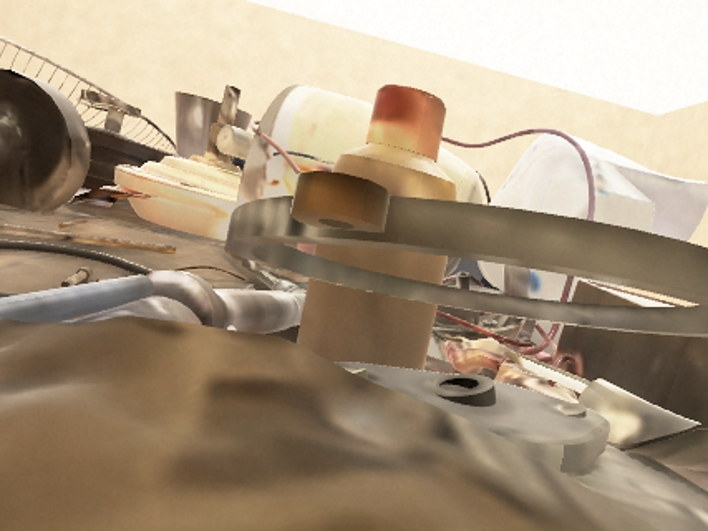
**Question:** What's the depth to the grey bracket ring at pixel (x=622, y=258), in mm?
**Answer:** 49 millimetres

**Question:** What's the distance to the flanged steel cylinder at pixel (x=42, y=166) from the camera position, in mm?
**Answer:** 346 millimetres

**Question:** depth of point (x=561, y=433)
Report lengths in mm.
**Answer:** 80 millimetres

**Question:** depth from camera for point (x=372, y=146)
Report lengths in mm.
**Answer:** 160 millimetres

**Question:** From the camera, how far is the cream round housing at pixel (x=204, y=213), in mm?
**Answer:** 421 millimetres

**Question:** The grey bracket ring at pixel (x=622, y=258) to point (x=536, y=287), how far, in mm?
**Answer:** 263 millimetres

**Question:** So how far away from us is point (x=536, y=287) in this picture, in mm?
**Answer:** 298 millimetres

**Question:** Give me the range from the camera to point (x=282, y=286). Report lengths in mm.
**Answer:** 270 millimetres

